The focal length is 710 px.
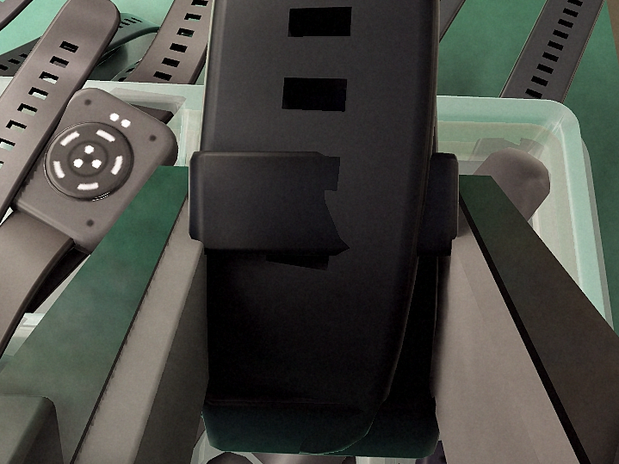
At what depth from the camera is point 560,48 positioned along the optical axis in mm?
259

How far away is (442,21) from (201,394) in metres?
0.210

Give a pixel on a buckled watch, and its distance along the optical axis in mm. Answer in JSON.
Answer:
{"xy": [316, 252], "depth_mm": 59}

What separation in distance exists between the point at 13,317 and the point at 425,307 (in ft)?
0.487

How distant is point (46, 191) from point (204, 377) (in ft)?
0.507

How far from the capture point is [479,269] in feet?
0.179

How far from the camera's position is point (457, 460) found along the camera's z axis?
0.178ft

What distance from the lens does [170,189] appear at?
0.068 m

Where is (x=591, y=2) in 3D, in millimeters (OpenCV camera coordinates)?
(106, -86, 270)

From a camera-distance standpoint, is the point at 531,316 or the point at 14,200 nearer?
the point at 531,316

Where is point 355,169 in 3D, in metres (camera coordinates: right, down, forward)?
(0.004, -0.005, 0.058)

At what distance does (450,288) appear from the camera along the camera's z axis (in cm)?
5.9

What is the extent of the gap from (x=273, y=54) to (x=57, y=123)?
163 mm

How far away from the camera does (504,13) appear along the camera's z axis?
348 mm

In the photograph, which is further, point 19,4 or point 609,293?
point 609,293

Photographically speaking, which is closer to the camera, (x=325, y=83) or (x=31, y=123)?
(x=325, y=83)

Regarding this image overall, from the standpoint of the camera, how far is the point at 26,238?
0.194 meters

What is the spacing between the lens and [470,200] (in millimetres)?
68
